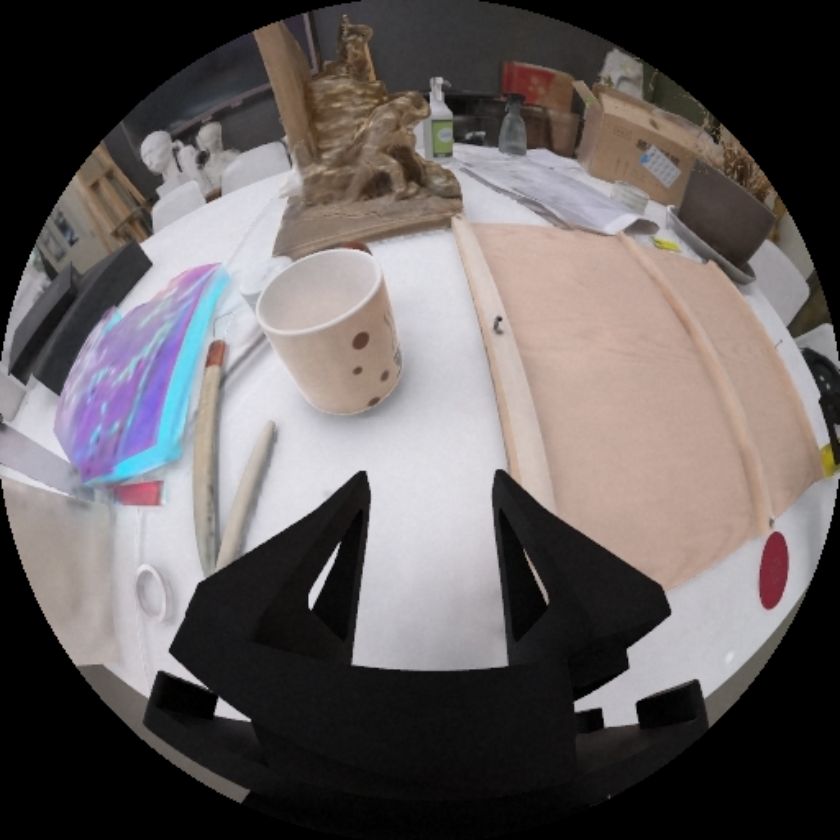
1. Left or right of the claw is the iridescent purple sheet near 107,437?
Left!
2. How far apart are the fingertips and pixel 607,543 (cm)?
About 14.9 cm.
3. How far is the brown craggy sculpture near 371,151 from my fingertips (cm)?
approx 40.8 cm
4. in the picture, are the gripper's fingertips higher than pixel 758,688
Yes.
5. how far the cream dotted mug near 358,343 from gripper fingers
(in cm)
Close to 9.2 cm.
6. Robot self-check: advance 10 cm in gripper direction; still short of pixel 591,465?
no
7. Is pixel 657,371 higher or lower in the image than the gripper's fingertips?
In the image, pixel 657,371 appears higher than the gripper's fingertips.
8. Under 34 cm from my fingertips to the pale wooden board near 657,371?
yes
